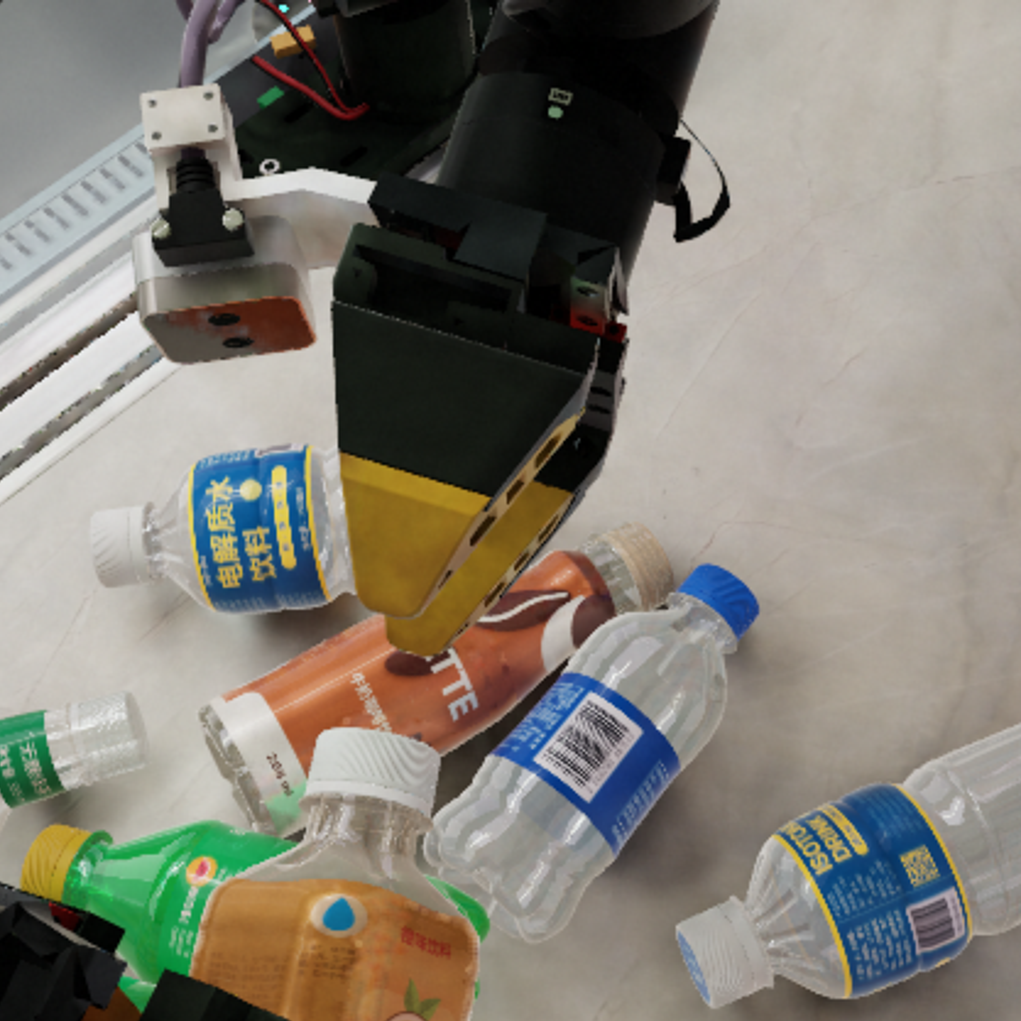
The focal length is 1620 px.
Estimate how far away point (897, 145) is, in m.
0.757
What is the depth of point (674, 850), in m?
0.601
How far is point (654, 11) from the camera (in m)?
0.387
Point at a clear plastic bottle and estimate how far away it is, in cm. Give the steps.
Pixel: (493, 845)
Endpoints: (536, 703), (653, 804)
Apparent span = √((653 − 536)² + (804 − 703)²) = 155 px
Actual span ≈ 5.5 cm
Depth = focal length × actual span / apparent span = 1620 × 5.5 / 155 = 57.5 cm
